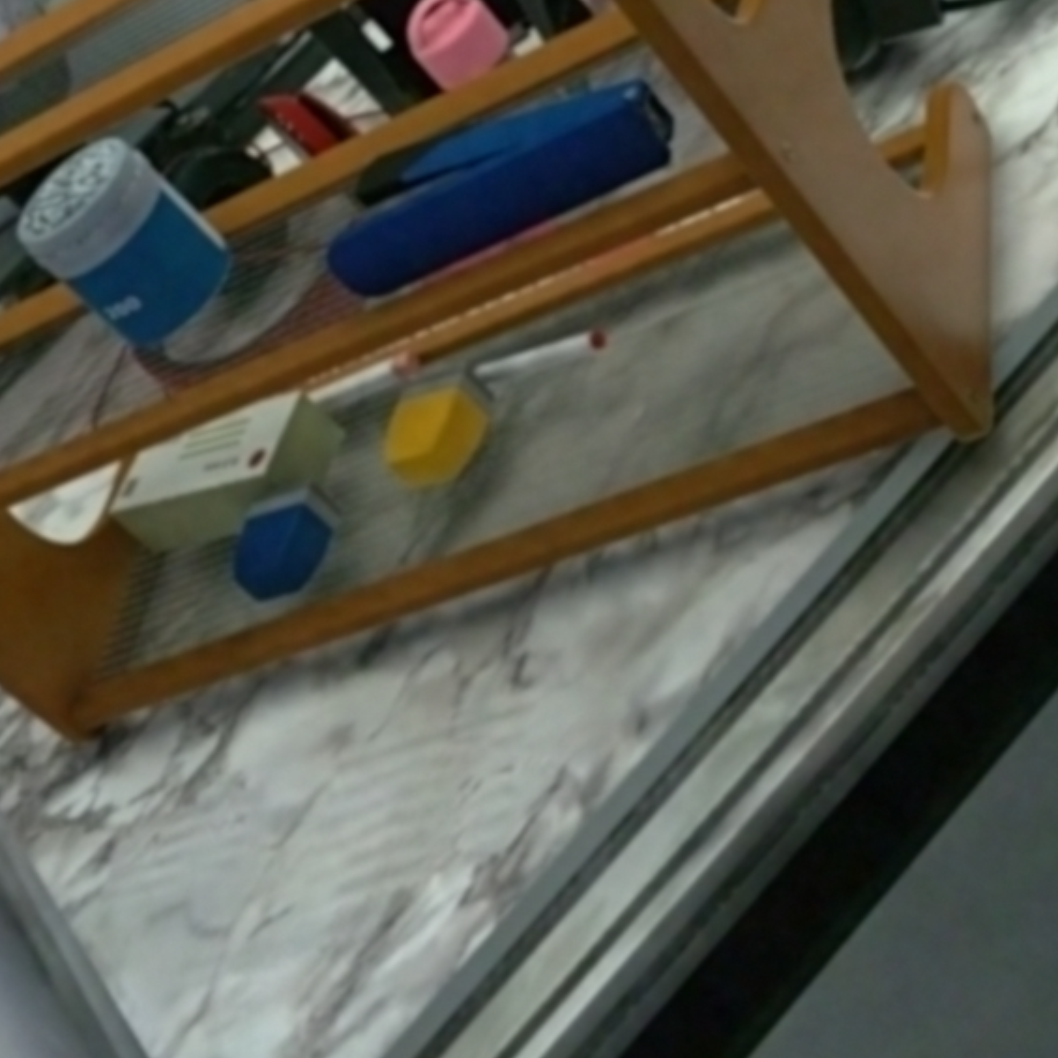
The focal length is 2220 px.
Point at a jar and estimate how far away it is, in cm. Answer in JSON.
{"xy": [135, 276], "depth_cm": 94.5}
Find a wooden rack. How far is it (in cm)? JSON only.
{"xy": [697, 347], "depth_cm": 97.1}
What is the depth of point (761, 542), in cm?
89.0
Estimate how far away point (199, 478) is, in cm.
108.4
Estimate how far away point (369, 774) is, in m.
0.940
